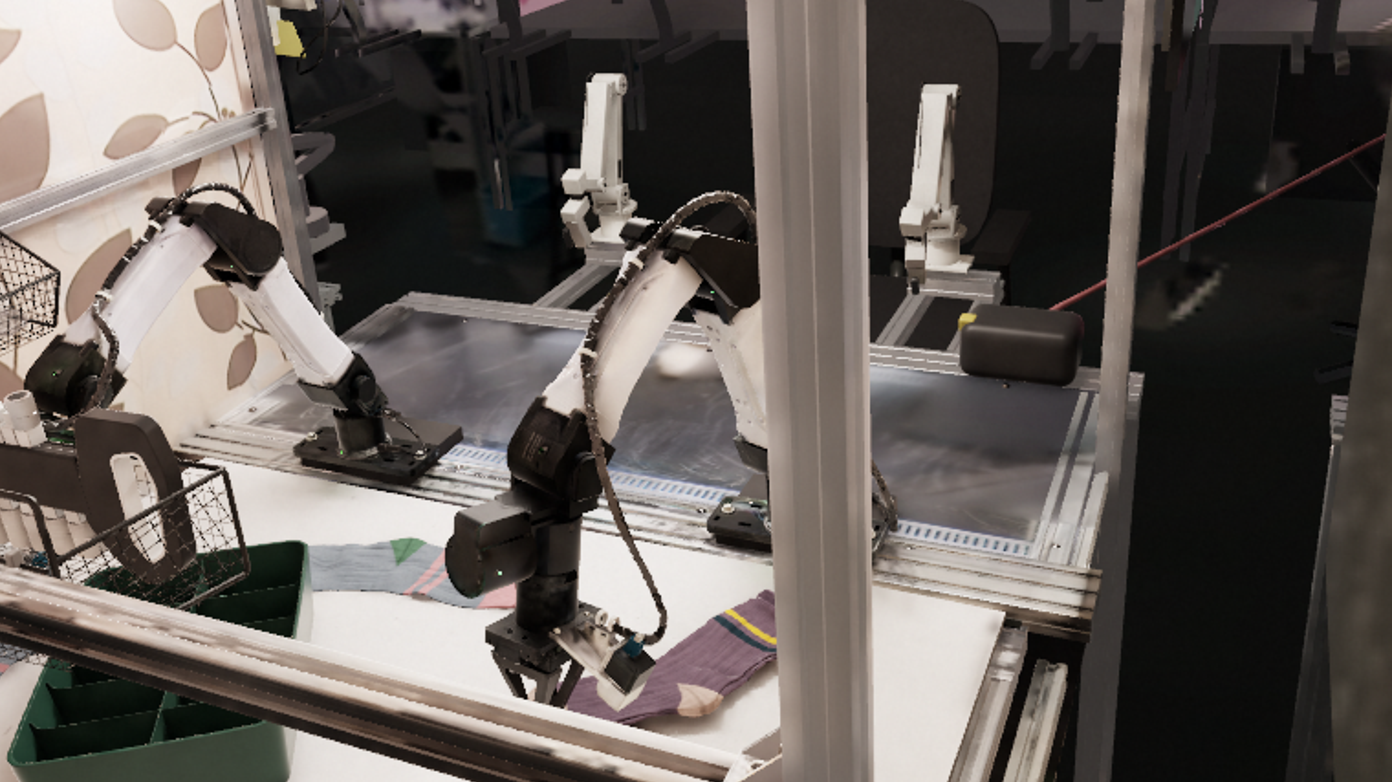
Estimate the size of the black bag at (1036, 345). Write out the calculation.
True span ≈ 16.5 cm
Edge pixels: (960, 339), (1082, 350)
Span in pixels = √((1082 − 960)² + (350 − 339)²) = 122 px
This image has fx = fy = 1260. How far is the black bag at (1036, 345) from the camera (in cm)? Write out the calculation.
Distance from the camera = focal length × true span / span in pixels = 1260 × 16.5 / 122 = 170.4 cm
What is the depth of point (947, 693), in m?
1.20
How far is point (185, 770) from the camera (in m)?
1.11
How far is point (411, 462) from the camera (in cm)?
164.2
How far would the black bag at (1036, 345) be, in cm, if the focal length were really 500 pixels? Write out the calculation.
Distance from the camera = focal length × true span / span in pixels = 500 × 16.5 / 122 = 67.6 cm
